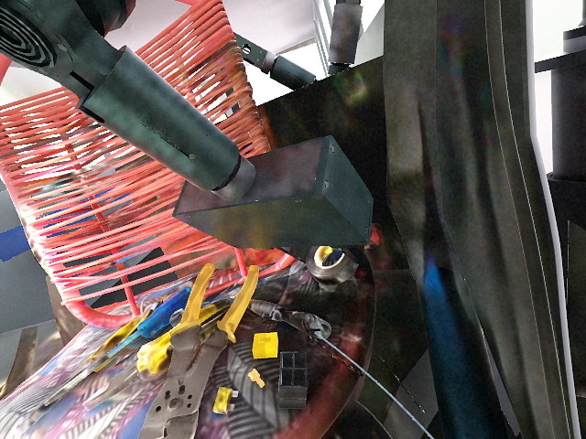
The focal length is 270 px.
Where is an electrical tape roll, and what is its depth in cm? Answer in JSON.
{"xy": [318, 271], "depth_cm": 30.9}
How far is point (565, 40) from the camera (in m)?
0.346
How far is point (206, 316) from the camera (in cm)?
33.1
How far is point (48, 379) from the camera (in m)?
0.343
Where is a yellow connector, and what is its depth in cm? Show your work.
Pixel: (266, 347)
Endpoints: (252, 345), (277, 345)
Size in the image = 277 - 252 = 25 px
Actual size ~ 2.3 cm
Depth = focal length * actual size / size in the image = 270 * 2.3 / 25 = 24.8 cm
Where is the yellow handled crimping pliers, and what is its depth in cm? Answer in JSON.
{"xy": [184, 338], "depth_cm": 27.2}
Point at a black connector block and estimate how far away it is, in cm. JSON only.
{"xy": [291, 398], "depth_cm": 20.8}
